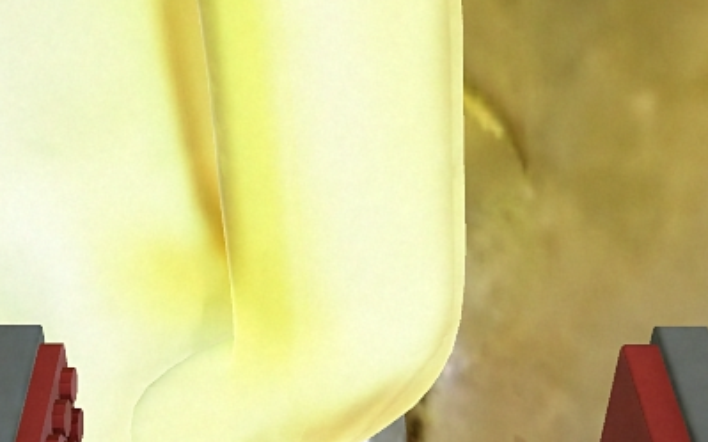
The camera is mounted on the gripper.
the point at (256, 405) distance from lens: 13.4 cm
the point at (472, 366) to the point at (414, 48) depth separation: 14.5 cm
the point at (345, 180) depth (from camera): 12.0 cm
